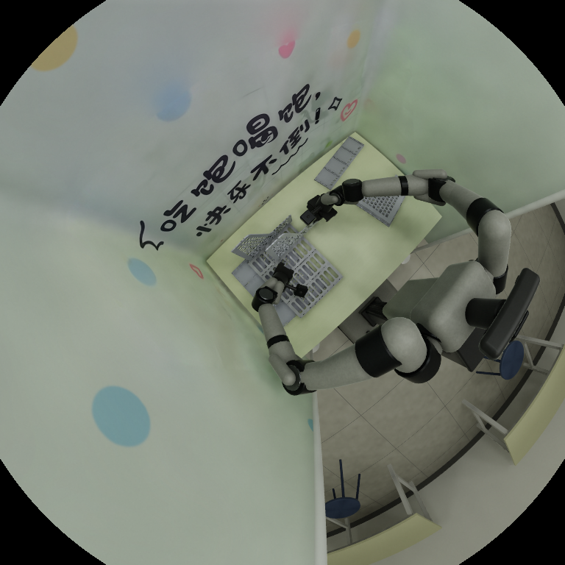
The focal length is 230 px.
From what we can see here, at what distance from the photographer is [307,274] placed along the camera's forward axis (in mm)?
934

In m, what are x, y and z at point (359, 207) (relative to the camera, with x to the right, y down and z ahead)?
(0.336, -0.330, 0.928)

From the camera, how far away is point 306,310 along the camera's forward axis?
0.93 m

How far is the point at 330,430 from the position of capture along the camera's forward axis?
1.63 m

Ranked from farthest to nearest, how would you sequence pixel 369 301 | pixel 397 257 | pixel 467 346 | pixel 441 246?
pixel 441 246 > pixel 369 301 > pixel 397 257 > pixel 467 346

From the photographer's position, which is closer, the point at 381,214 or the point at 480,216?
the point at 480,216

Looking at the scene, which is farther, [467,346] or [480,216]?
[467,346]

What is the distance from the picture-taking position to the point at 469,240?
154.3 cm

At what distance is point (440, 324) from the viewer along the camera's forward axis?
0.37 metres

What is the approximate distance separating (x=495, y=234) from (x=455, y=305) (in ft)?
0.57

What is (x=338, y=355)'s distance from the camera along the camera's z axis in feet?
1.42

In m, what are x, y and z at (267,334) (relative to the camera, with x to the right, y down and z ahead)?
(-0.042, 0.144, 0.624)

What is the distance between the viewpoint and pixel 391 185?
584mm

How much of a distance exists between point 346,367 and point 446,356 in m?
0.41

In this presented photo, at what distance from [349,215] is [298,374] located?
714mm

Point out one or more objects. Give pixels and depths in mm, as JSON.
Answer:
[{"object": "grey slotted panel", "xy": [301, 262], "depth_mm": 943}]

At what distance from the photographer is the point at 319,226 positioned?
0.95 metres

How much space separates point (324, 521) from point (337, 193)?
830 millimetres
